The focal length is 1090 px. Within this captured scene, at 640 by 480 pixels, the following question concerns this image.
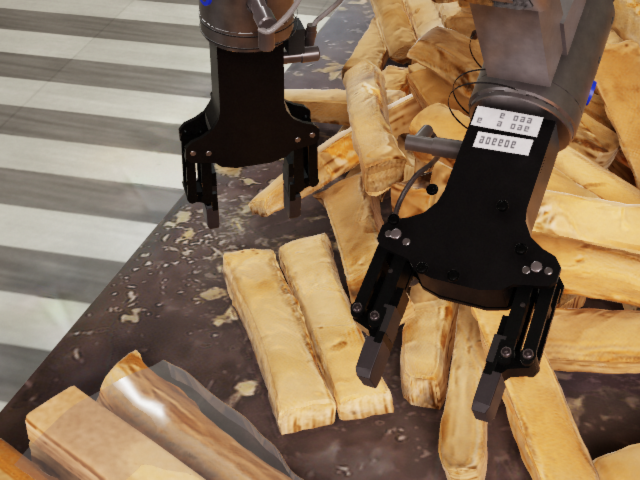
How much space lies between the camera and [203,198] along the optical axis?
73.8cm

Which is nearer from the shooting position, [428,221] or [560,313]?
[428,221]

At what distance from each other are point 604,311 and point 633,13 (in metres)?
0.332

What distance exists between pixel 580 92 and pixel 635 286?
17.8cm

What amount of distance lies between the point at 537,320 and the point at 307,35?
0.892 ft

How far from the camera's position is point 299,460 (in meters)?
0.655

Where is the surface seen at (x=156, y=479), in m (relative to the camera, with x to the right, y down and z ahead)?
(-0.087, 0.128, 0.582)

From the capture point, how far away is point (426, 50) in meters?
0.861

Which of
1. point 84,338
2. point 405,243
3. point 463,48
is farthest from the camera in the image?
point 463,48

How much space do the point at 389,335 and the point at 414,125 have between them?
11.97 inches

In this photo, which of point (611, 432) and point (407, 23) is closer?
point (611, 432)

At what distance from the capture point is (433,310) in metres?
0.732

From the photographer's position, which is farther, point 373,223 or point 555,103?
point 373,223

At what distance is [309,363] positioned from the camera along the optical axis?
69.9cm

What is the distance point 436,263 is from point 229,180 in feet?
1.430

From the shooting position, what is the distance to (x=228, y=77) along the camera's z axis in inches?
26.69

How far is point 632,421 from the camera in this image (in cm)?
67.6

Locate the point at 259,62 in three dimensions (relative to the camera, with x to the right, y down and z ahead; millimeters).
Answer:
(-38, -110, 677)

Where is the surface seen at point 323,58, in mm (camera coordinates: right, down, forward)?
(4, -188, 1131)

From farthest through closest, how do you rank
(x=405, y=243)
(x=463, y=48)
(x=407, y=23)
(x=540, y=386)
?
(x=407, y=23), (x=463, y=48), (x=540, y=386), (x=405, y=243)

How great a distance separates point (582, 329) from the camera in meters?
0.677

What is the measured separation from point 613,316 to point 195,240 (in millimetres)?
336

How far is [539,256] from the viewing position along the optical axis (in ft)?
1.663
